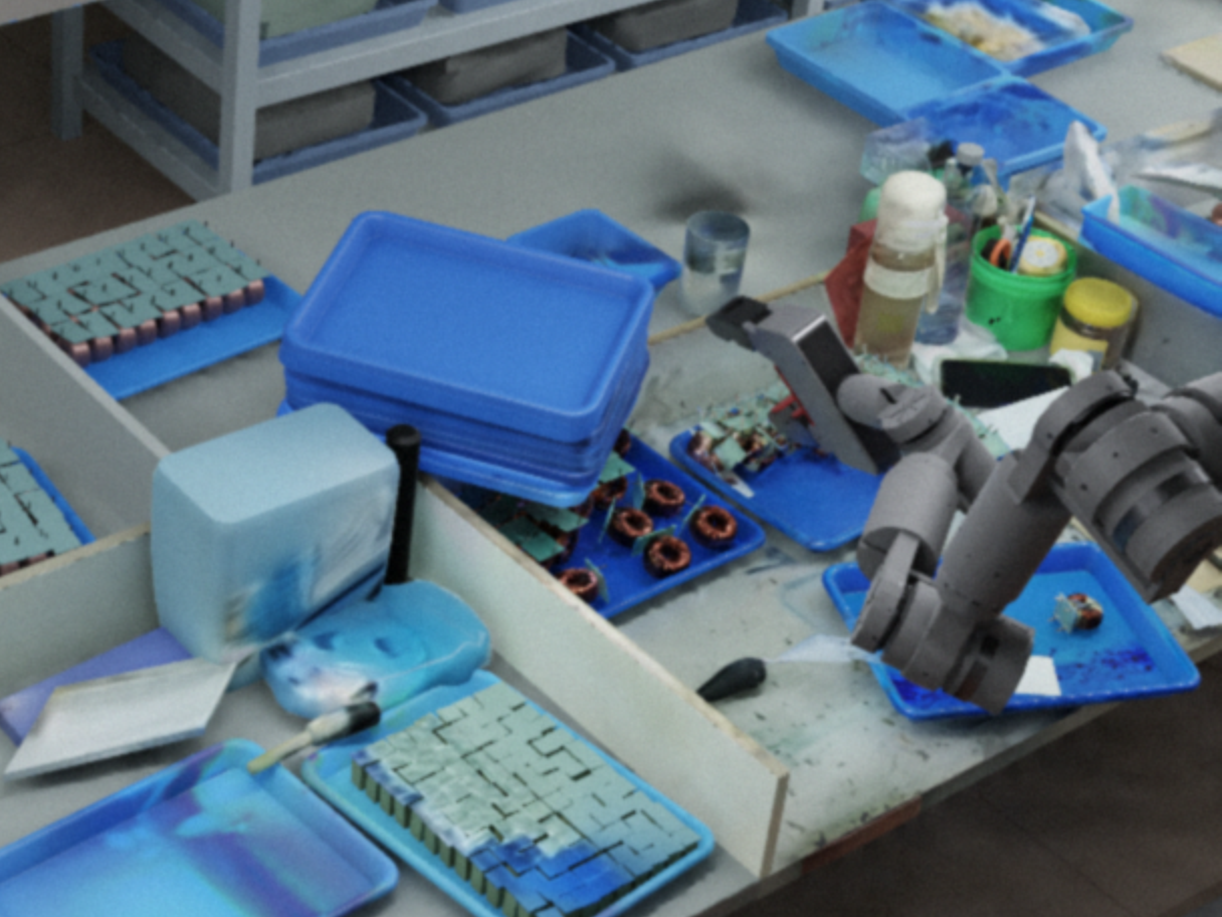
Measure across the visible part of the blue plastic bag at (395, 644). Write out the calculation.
Actual size ≈ 22.4 cm
Opposite edges: (271, 690), (477, 615)
Apparent size = √((477 − 271)² + (690 − 615)²) = 219 px
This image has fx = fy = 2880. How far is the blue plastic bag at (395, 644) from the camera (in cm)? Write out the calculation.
Distance from the camera = focal length × actual size / apparent size = 2880 × 22.4 / 219 = 294.6 cm
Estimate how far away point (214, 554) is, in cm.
270.9
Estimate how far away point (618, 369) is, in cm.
289.3
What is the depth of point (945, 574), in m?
2.421
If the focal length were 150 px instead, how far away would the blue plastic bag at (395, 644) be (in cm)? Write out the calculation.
Distance from the camera = focal length × actual size / apparent size = 150 × 22.4 / 219 = 15.3 cm
